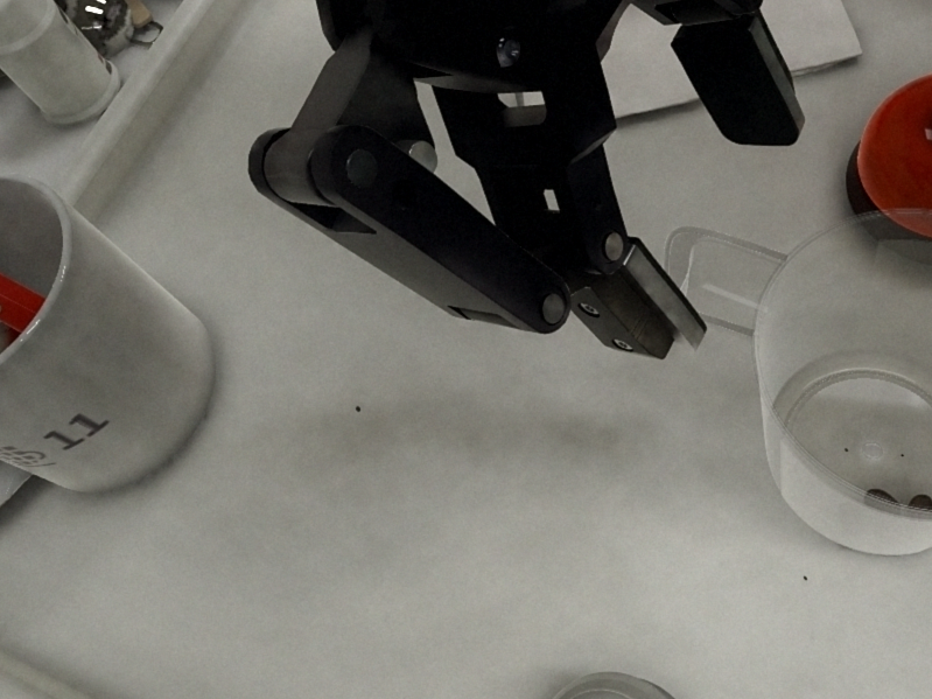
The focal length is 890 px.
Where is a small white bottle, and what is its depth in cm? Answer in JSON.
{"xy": [51, 61], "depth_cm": 41.1}
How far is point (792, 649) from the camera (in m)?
0.267
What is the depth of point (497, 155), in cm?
17.1
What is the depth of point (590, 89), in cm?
15.7
